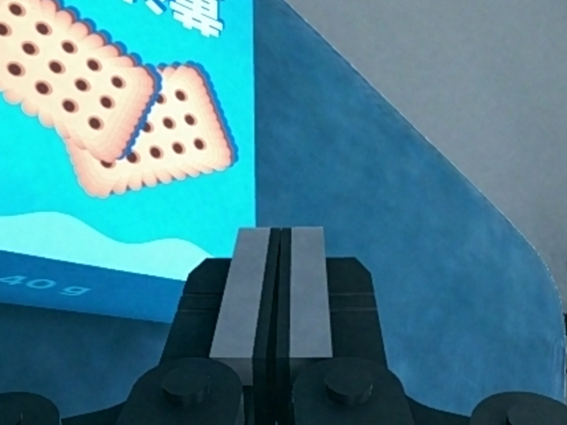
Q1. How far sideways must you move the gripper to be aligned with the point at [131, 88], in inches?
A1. left: 2.2

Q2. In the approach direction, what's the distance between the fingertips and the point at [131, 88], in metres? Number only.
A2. 0.139

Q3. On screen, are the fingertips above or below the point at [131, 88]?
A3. below

